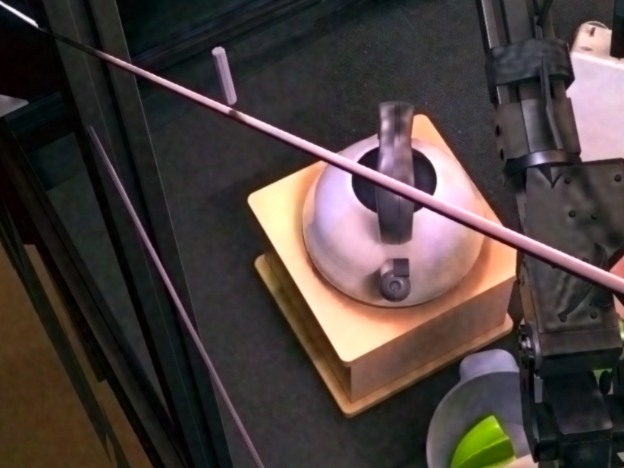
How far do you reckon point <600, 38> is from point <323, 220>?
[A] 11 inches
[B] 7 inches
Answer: [A]
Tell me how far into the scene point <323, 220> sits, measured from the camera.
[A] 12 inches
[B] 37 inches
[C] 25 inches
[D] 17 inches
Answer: [B]
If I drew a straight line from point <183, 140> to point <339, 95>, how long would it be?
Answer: 5 inches
